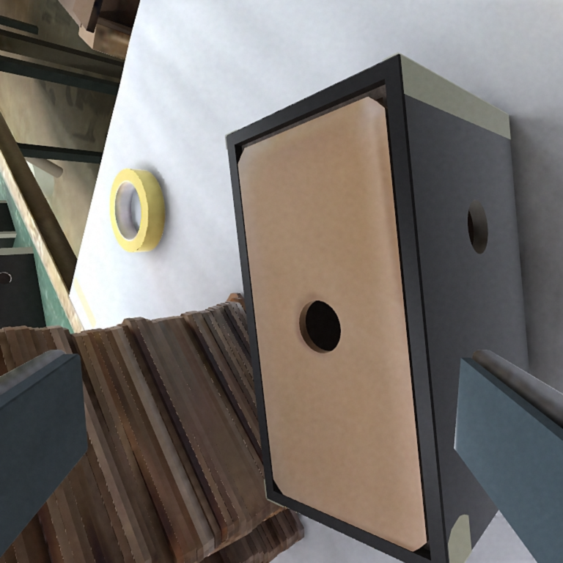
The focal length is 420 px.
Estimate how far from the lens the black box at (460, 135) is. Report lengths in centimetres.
The camera is 19.8 cm from the black box at (460, 135).
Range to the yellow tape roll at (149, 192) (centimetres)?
It's roughly 52.3 cm from the lens.
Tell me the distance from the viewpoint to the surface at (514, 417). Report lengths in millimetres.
It's about 65 mm away.
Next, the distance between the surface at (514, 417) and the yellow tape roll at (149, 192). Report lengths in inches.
Best guess: 20.4 in.
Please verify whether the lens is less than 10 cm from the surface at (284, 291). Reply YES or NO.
NO
